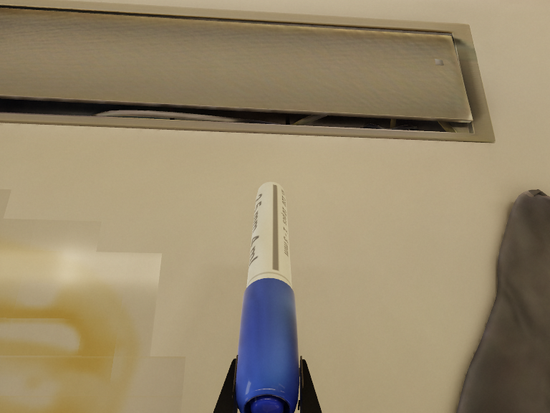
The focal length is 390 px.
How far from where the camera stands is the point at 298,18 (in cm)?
39.1

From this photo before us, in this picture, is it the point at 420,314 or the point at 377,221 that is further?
the point at 377,221

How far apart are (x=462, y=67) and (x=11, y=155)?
410mm

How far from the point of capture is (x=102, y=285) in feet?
0.925

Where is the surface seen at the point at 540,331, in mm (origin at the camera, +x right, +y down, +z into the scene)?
(193, 91, 285)

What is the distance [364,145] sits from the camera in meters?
0.343

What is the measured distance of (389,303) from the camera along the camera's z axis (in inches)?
11.50

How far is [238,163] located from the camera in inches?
12.88

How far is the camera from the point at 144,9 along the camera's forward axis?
15.00 inches

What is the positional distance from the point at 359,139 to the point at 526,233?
0.503 feet

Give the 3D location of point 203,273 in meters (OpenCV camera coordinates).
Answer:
(-0.053, 0.050, 0.291)

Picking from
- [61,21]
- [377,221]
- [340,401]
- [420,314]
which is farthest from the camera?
[61,21]

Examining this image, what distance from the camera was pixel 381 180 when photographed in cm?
33.1

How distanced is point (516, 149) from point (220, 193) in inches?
10.51

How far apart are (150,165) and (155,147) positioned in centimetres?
1.8

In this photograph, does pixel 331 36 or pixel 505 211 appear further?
pixel 331 36

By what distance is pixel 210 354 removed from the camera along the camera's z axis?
0.270 meters
